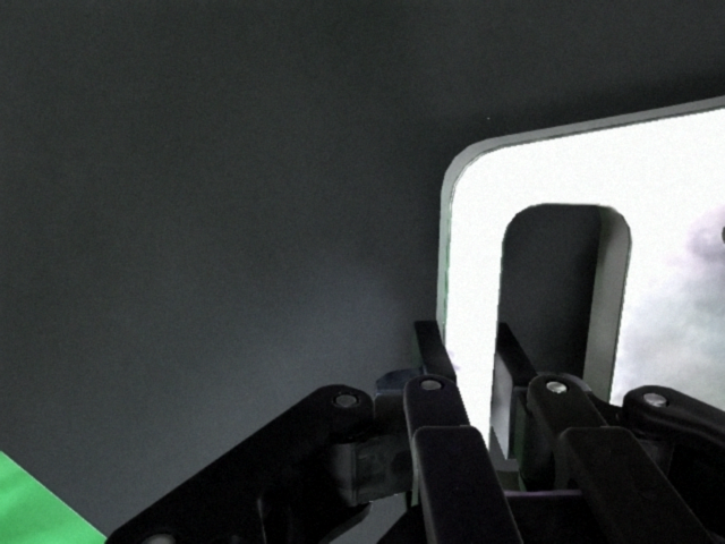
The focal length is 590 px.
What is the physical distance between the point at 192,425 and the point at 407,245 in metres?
0.117

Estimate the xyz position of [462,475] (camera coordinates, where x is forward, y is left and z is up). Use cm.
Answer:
(8.9, -1.5, -3.1)

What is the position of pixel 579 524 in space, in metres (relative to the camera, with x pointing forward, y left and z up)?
(0.089, -0.033, -0.038)

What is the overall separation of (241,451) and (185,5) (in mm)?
156

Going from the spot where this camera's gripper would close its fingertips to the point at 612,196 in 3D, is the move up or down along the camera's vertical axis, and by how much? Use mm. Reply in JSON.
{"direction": "up", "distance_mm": 42}

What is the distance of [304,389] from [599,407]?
12.4cm

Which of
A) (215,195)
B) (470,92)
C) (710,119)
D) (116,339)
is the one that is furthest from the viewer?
(116,339)

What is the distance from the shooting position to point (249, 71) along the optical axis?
7.75 inches

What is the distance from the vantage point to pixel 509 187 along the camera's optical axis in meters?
0.138

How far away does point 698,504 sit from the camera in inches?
4.76

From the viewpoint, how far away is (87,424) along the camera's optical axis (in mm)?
248

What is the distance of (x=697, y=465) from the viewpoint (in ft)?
0.393

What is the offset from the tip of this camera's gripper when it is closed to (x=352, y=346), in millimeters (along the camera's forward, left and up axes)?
(46, 31, -4)

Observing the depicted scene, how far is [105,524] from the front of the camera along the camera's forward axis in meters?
0.261

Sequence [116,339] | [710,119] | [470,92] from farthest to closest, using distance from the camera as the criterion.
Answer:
1. [116,339]
2. [470,92]
3. [710,119]

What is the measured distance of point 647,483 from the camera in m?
0.089

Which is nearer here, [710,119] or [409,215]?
[710,119]

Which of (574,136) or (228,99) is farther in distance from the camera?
(228,99)

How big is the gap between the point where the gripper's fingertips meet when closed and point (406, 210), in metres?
0.055

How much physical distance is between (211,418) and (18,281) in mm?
94

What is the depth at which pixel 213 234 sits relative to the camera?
0.215 meters

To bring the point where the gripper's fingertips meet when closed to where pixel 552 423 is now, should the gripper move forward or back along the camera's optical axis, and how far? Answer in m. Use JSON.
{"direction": "back", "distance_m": 0.059}

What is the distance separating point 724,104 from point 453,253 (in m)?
0.069

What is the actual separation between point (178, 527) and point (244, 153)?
14.4 cm

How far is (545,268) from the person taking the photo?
19.8 centimetres

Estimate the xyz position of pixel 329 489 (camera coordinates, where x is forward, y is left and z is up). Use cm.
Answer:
(12.3, 0.7, -4.6)
